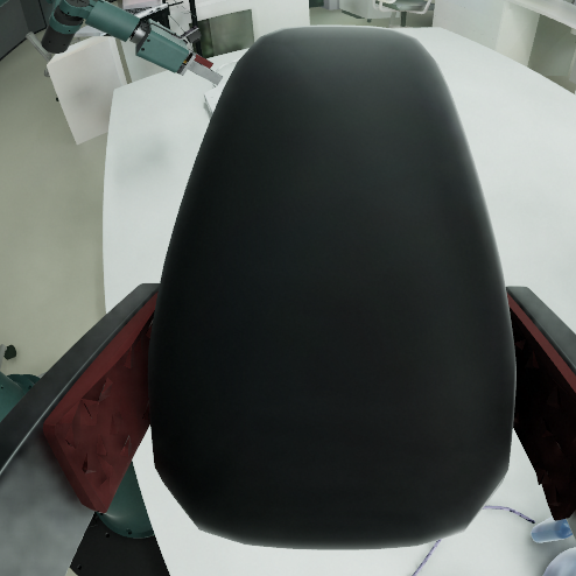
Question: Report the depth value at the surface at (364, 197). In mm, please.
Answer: 51 millimeters

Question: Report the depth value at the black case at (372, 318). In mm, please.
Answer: 44 millimeters

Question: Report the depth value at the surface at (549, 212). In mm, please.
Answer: 496 millimeters

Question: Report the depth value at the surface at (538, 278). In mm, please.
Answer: 422 millimeters

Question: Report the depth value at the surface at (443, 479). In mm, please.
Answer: 39 millimeters

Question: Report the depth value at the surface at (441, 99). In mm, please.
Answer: 66 millimeters

